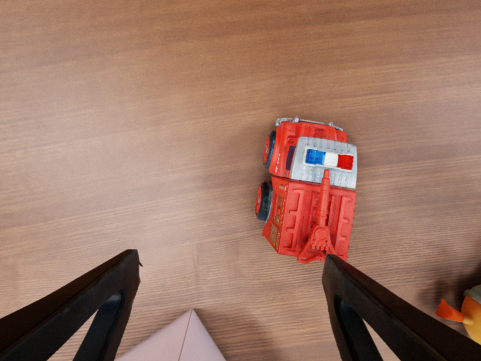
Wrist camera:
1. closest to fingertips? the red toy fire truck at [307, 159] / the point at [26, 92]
the red toy fire truck at [307, 159]
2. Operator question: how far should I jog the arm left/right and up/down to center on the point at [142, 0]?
left by 8.3 cm, up by 13.7 cm
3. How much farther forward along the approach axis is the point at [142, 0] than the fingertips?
17.4 cm
